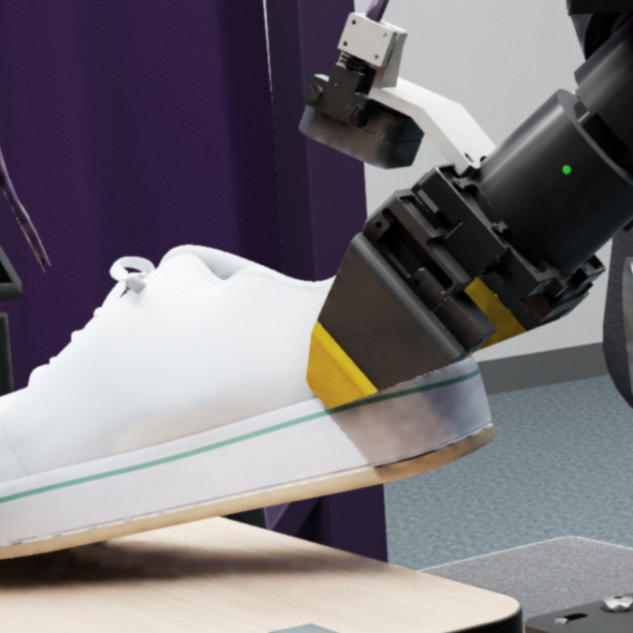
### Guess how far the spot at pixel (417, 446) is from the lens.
The camera is 34.4 in from the spot at pixel (417, 446).

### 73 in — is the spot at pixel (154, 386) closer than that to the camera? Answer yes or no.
yes

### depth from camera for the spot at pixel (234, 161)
I'd say 100.6 in.

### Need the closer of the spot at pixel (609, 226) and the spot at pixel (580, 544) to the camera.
The spot at pixel (609, 226) is closest.

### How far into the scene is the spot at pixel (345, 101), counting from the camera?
Close to 34.6 in.

